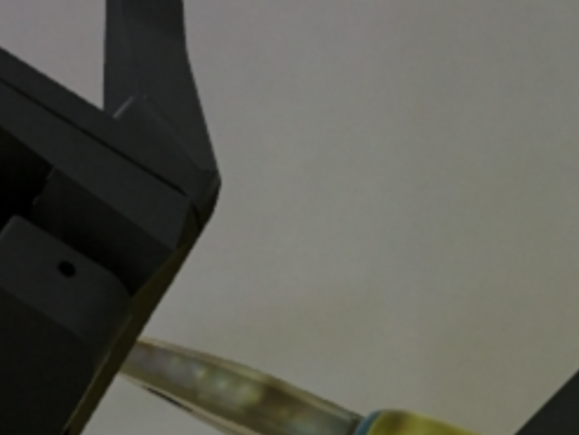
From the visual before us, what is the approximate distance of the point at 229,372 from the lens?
68.7cm

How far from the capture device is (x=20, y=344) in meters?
0.473

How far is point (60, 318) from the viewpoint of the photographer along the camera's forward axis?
46.9cm

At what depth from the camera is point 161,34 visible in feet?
1.732

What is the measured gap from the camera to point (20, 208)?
1.610ft

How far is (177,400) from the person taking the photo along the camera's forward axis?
2.284ft

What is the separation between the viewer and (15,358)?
0.474m

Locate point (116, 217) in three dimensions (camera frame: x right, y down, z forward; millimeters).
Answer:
(-22, 0, 481)

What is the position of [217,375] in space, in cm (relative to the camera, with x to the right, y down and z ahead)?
(-1.3, 2.8, 68.7)

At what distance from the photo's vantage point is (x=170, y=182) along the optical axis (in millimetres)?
487

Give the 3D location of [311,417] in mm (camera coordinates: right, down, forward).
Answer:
(4, 35, 679)

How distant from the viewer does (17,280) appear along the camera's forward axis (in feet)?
1.544
